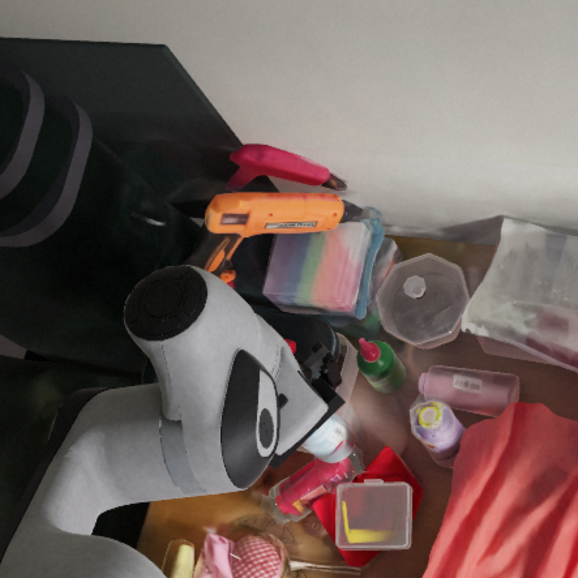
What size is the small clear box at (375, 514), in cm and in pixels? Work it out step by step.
Physical span ≈ 9.3 cm
Edge pixels: (335, 514), (412, 514)
Apparent span = 412 - 335 = 77 px
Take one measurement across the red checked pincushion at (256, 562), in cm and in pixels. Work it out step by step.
Physical span ≈ 7.0 cm
Edge pixels: (232, 562), (289, 562)
Apparent span = 289 - 232 = 57 px
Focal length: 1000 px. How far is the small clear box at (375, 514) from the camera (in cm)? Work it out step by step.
Distance = focal length * physical span / apparent span = 1000 * 9.3 / 77 = 120.8 cm
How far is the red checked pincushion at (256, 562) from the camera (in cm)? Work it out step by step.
Distance = focal length * physical span / apparent span = 1000 * 7.0 / 57 = 122.8 cm
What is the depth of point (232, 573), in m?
1.229
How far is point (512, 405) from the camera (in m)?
1.158
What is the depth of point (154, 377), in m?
1.264
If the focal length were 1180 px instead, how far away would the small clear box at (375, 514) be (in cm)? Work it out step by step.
Distance = focal length * physical span / apparent span = 1180 * 9.3 / 77 = 142.5 cm
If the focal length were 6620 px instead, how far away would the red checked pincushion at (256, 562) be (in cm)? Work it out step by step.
Distance = focal length * physical span / apparent span = 6620 * 7.0 / 57 = 813.0 cm
